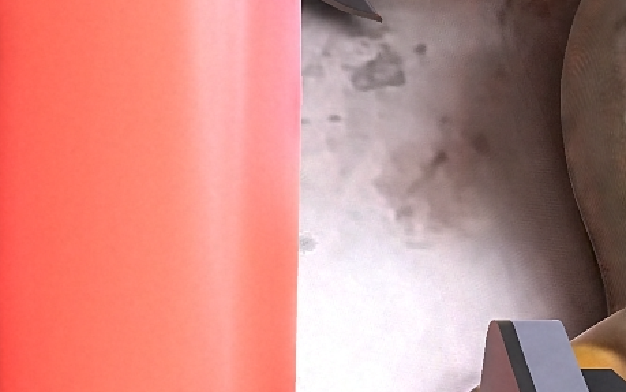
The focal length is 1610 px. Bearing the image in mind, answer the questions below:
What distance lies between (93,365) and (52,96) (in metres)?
0.027

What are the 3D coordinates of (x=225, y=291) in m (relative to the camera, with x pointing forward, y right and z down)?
(0.164, -0.009, 0.010)

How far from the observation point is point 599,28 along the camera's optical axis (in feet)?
1.140

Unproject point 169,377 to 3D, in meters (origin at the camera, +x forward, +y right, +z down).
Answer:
(0.161, -0.014, 0.018)

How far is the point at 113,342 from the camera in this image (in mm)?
160

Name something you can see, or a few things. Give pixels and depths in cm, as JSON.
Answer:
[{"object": "red candle", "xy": [184, 321], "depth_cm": 16.2}]

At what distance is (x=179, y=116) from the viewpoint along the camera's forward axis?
161mm

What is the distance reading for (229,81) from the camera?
16.4 cm

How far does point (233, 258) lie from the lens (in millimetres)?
165

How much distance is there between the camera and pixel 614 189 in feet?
1.131

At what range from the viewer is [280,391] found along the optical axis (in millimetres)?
171

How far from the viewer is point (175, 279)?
0.529ft
